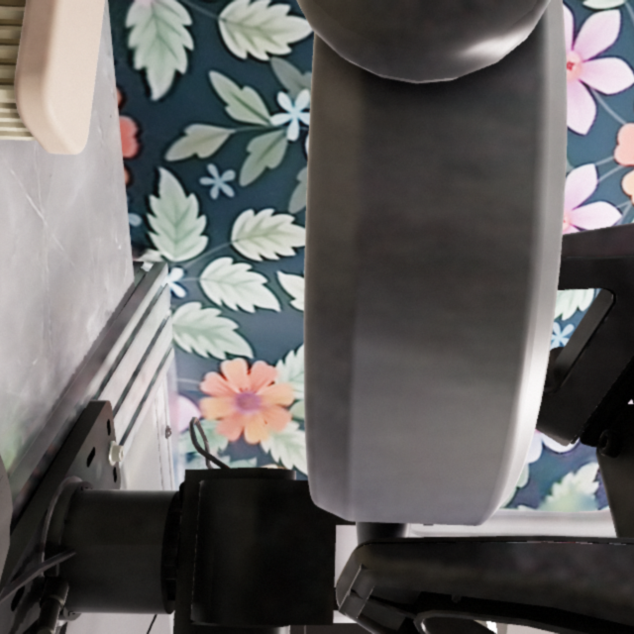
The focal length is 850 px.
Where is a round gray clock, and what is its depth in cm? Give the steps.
Position in the image: (466, 316)
Opposite edges: (304, 272), (559, 268)
Apparent size = sqrt((559 - 304)**2 + (272 - 268)**2) = 255 px
Actual size ~ 3.0 cm
Depth = focal length * actual size / apparent size = 850 * 3.0 / 255 = 10.0 cm
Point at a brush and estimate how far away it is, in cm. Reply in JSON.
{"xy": [56, 86], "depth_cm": 36.6}
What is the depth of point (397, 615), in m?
0.138
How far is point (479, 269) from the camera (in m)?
0.096
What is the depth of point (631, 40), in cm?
64.4
